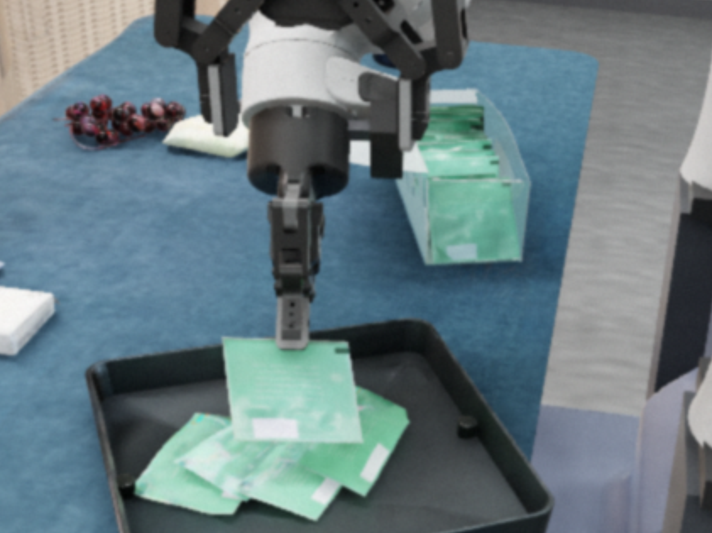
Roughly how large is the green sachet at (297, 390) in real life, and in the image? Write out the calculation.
Real span: about 8.8 cm
Endpoints: (228, 389), (354, 391)
Span in pixels = sqrt((354 - 228)^2 + (391 - 389)^2) = 126 px
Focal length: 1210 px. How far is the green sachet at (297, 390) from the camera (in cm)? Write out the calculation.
Depth = focal length * real span / span in pixels = 1210 * 8.8 / 126 = 84.5 cm
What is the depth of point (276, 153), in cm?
86.4
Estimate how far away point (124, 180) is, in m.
1.300
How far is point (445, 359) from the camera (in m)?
0.967
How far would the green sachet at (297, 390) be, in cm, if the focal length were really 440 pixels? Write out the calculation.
Depth = focal length * real span / span in pixels = 440 * 8.8 / 126 = 30.7 cm
